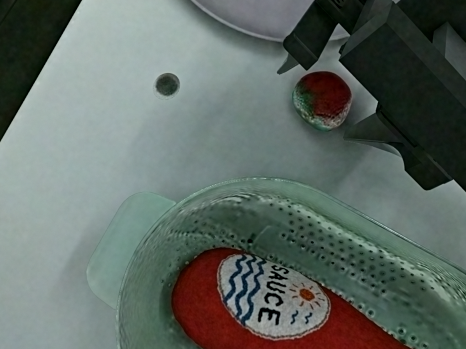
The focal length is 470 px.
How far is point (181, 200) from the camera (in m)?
0.295
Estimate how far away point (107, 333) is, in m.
0.382
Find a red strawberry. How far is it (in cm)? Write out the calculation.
Location: (315, 106)
Opposite edges: (301, 78), (343, 120)
Size in pixels = √((343 − 301)² + (120 − 78)²) = 59 px
Real size ≈ 4.8 cm
Distance = focal length × real size ÷ size in pixels = 470 × 4.8 ÷ 59 = 38.2 cm
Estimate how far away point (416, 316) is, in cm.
36.7
